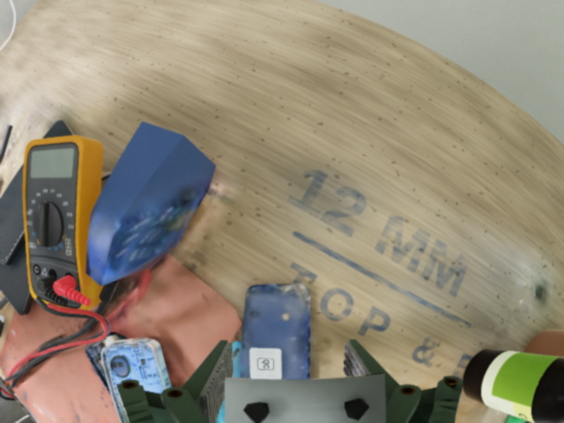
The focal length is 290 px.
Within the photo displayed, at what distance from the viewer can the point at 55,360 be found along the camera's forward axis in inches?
8.04

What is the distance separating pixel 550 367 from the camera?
0.120 metres

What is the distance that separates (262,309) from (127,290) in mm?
122

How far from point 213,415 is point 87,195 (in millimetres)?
176

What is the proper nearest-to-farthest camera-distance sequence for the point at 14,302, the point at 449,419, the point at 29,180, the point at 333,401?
the point at 333,401
the point at 449,419
the point at 29,180
the point at 14,302

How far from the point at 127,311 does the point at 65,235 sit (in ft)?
0.282

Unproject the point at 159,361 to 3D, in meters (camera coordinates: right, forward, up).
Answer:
(-0.098, 0.195, -0.120)

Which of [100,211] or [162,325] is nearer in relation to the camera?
[100,211]

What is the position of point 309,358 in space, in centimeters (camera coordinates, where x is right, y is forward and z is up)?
(2.2, 20.9, -11.6)

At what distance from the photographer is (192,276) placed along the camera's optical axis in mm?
228

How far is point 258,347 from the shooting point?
208 mm

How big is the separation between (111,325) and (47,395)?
0.140m

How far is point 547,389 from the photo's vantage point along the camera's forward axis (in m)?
0.110

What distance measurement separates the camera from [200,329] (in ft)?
0.715

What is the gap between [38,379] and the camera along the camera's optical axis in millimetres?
197

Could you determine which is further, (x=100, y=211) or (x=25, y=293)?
(x=25, y=293)

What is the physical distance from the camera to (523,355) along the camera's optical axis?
6.19 inches
